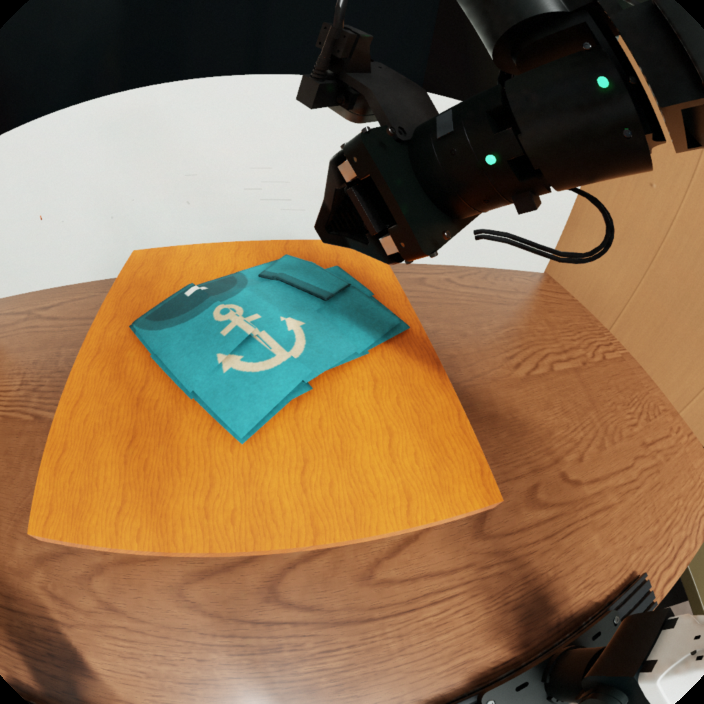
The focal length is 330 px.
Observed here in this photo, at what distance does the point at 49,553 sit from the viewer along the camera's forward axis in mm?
207

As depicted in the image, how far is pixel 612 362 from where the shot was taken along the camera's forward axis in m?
0.58

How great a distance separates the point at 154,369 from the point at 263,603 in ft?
0.86

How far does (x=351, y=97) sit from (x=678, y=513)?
742 mm

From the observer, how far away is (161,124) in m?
0.39

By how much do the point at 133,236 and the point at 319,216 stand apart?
52.1 cm

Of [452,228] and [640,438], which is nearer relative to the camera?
[452,228]

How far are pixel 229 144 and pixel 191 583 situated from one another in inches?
24.26

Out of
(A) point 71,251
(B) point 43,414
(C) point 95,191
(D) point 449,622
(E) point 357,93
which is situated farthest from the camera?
(A) point 71,251

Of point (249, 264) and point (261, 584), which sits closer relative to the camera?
point (261, 584)

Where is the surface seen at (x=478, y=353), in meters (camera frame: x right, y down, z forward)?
(0.217, 0.002, 0.536)

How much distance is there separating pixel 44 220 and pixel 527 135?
76.6 cm

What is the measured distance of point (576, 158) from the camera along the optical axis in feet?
0.29

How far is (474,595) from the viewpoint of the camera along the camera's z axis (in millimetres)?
266

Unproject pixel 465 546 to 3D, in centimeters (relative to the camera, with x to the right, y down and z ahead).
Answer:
(12.6, 21.6, 30.7)

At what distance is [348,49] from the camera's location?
4.33 inches

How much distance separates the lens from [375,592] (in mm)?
266

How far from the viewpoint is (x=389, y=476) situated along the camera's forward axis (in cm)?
26.6

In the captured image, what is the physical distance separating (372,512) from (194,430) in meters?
0.17

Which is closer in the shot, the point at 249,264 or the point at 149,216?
the point at 249,264

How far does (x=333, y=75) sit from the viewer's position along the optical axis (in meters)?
0.14

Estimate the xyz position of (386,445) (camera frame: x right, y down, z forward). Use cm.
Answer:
(3.1, 8.4, 28.7)

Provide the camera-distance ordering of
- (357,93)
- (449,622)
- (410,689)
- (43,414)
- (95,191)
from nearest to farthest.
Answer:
1. (357,93)
2. (410,689)
3. (449,622)
4. (43,414)
5. (95,191)
